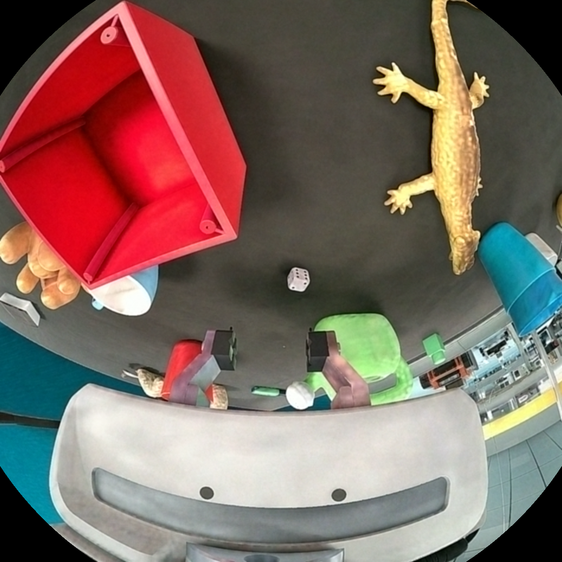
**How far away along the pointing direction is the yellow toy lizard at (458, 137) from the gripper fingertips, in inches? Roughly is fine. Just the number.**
2

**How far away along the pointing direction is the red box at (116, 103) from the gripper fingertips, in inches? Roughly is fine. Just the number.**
3

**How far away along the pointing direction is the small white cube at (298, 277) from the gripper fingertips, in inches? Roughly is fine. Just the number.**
3

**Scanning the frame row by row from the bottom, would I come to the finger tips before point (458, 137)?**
yes

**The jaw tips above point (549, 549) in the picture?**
yes

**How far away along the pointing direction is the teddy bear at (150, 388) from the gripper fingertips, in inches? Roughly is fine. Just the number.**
3

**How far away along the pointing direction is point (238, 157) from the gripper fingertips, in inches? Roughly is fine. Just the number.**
3

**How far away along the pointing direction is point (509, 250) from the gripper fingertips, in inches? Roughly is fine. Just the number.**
2

